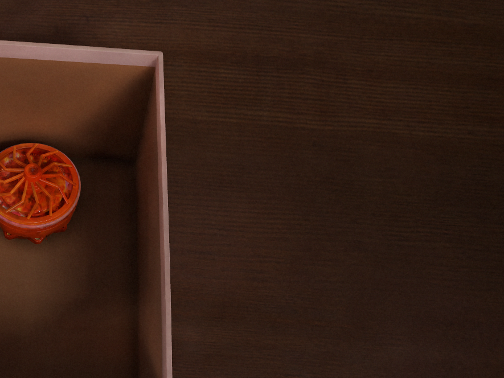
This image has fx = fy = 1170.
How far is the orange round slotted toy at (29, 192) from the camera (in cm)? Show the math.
Actual size ≈ 5.3 cm
Endpoints: (22, 238), (38, 143)
Apparent size = √((38 − 22)² + (238 − 143)²) = 96 px
Depth = focal length × actual size / apparent size = 1170 × 5.3 / 96 = 64.6 cm
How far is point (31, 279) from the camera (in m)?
0.616
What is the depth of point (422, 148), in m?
0.696
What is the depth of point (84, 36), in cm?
71.4
